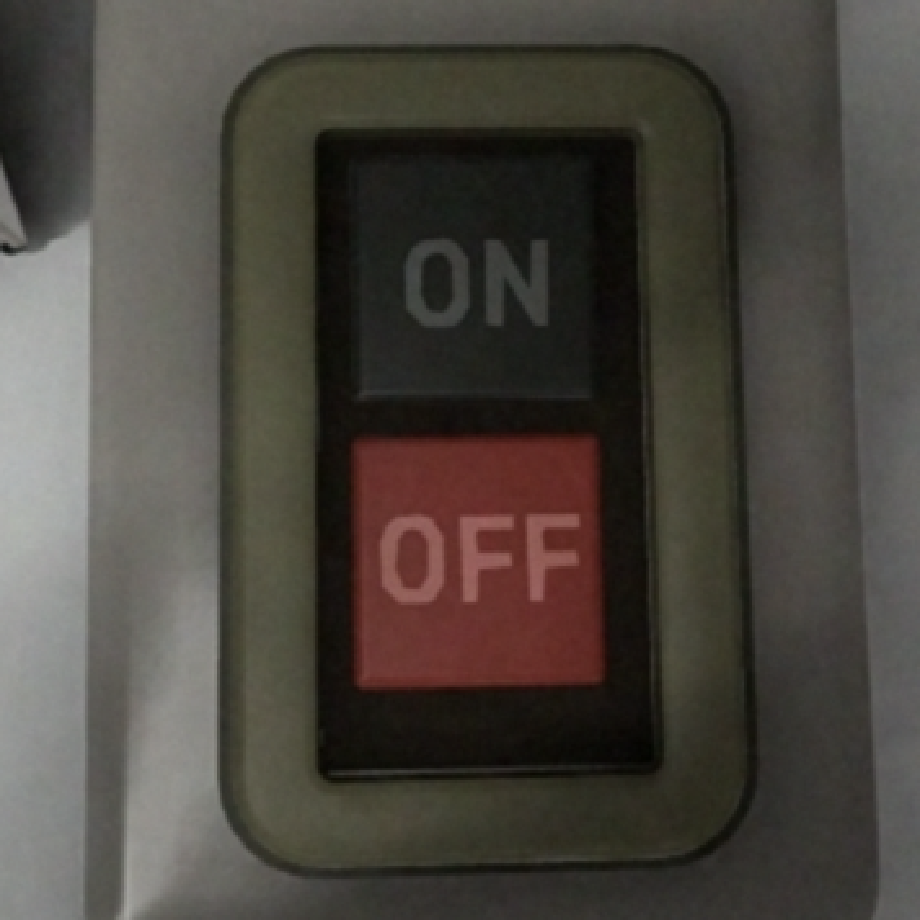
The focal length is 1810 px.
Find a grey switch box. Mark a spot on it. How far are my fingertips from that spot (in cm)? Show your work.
Where the fingertips would meet: pixel (453, 758), depth ≈ 11.3 cm
Grey switch box: pixel (585, 701), depth ≈ 11.8 cm
Forward = object depth - fingertip depth = 11.8 - 11.3 = 0.5 cm
Right of the fingertips ≈ 0.9 cm
Down from the fingertips ≈ -0.2 cm
Straight-line distance = √(forward² + right² + down²) = √(0.5² + 0.9² + (-0.2)²) = 1.0 cm
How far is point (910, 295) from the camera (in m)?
0.178
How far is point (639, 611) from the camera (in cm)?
11.9
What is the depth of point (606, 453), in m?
0.121
